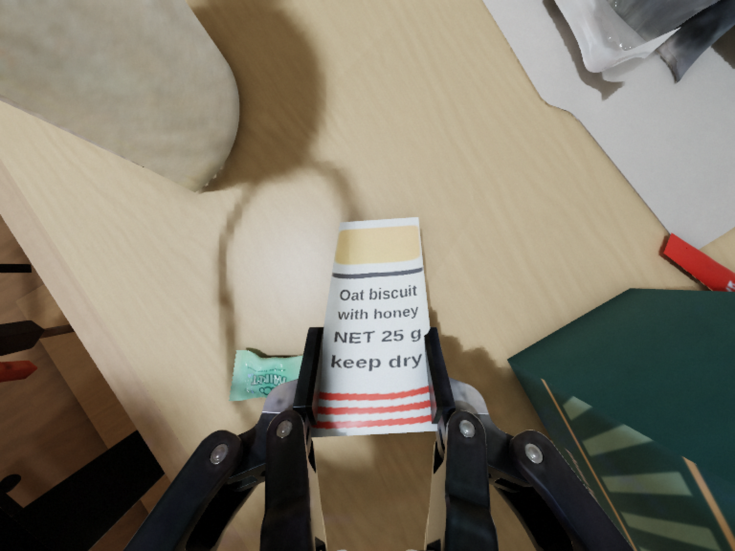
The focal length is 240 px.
### is the point at x=636, y=176 closer than 380 mm to the camera
Format: JSON
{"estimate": true}

### How much further away from here is the point at x=570, y=62 than the white packet located at x=388, y=297, in millimeters? Format: JSON
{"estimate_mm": 60}

### In this picture, how far from the camera is the point at x=441, y=203, in millimeters? Format: JSON
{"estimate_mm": 179}

### What's the camera depth reading for the point at x=498, y=152, in millimeters? Format: JSON
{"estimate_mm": 179}

### Say the depth of the point at x=200, y=544. Give it in millimeters. Format: JSON
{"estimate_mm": 72}

### How far away from the viewer does the point at x=395, y=409 sit, in millimeters? Format: JSON
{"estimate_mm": 95}

